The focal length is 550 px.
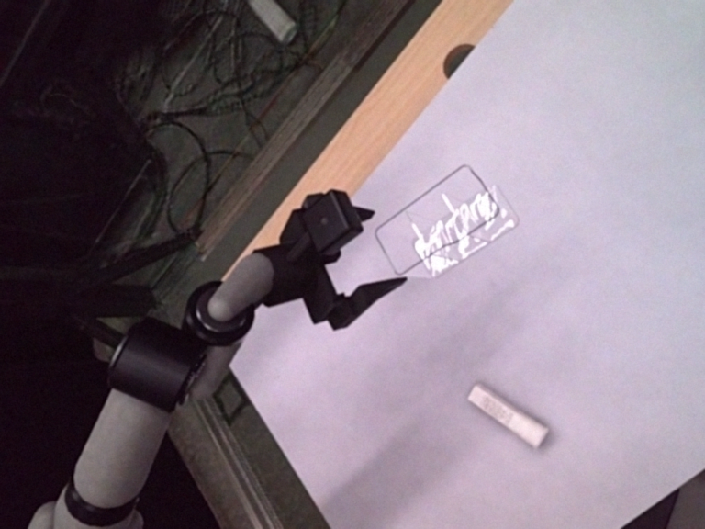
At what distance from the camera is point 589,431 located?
577mm

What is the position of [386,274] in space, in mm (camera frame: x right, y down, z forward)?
(44, 13, 715)

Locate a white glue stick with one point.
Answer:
[495,409]

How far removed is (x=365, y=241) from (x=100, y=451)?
1.331 ft

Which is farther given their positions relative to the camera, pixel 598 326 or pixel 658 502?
pixel 658 502

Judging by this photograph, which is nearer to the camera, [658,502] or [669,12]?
[669,12]

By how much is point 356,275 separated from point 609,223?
0.317 metres

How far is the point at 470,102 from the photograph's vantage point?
67.0 centimetres

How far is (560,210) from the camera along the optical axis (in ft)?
1.993

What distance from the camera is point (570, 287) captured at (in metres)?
0.597

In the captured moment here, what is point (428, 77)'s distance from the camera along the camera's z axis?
726mm

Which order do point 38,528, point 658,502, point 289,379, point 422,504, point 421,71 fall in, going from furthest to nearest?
point 658,502 > point 289,379 > point 421,71 > point 422,504 > point 38,528

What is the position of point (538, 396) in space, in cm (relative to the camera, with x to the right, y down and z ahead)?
(20.7, 14.7, 60.6)

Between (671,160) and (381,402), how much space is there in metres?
0.431

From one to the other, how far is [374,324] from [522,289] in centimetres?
19.8

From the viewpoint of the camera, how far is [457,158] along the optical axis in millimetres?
674

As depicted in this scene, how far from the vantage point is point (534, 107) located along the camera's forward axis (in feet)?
2.065

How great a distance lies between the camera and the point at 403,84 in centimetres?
74.4
